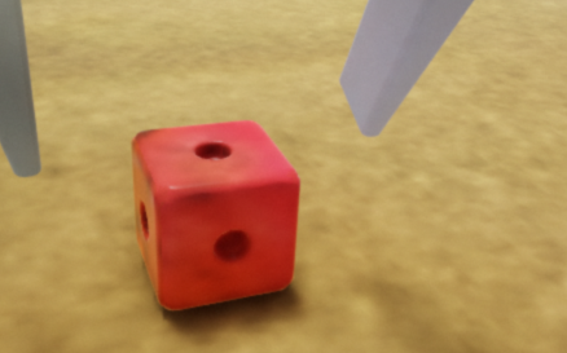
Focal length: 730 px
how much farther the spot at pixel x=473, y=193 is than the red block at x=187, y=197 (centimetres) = 7.3
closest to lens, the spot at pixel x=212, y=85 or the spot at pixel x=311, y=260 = spot at pixel x=311, y=260
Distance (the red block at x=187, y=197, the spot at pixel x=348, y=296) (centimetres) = 5.1
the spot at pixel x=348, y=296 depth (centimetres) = 18.2
